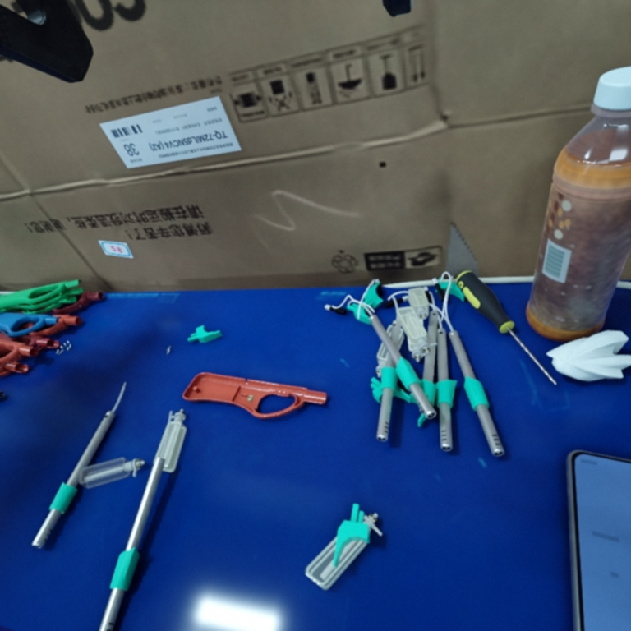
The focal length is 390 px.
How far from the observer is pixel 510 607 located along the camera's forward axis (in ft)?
0.781

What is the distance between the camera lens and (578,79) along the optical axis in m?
0.289

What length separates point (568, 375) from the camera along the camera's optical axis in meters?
0.318

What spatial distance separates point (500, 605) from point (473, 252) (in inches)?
12.24

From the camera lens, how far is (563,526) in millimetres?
261

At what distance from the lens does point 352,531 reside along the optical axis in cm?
26.8

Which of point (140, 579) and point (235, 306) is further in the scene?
point (235, 306)

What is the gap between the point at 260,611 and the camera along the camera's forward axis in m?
0.267

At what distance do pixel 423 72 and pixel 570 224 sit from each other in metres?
0.160

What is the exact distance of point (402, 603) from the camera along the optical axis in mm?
252

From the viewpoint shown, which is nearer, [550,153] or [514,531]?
[514,531]

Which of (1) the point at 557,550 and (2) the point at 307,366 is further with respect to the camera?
(2) the point at 307,366

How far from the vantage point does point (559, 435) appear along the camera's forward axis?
302 mm

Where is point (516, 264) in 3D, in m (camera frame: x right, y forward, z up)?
(0.216, 0.422, 0.054)

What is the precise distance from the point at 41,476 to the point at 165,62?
0.408 meters

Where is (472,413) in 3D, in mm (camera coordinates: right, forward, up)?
(132, 331, -83)

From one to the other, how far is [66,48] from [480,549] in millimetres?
332

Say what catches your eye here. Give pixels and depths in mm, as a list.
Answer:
- grey tube (386, 389): 343 mm
